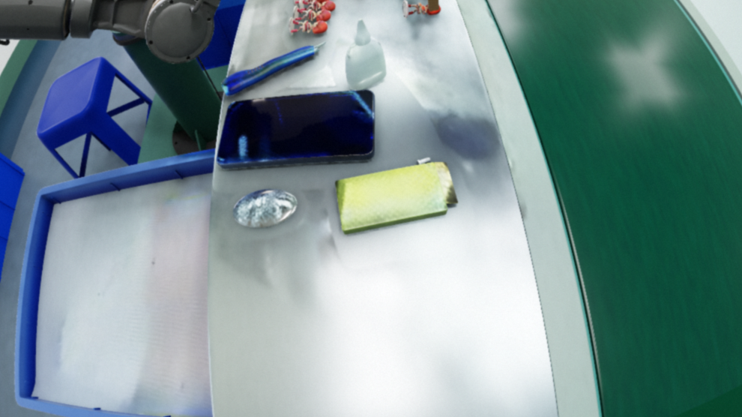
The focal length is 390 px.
At its longest, the yellow sponge measures roughly 11.3 cm.
Looking at the blue stool at pixel column 76, row 117 and the white glue bottle at pixel column 363, row 73, the camera sits closer to the white glue bottle.
Seen from the camera, the yellow sponge lies at a depth of 36.4 cm.
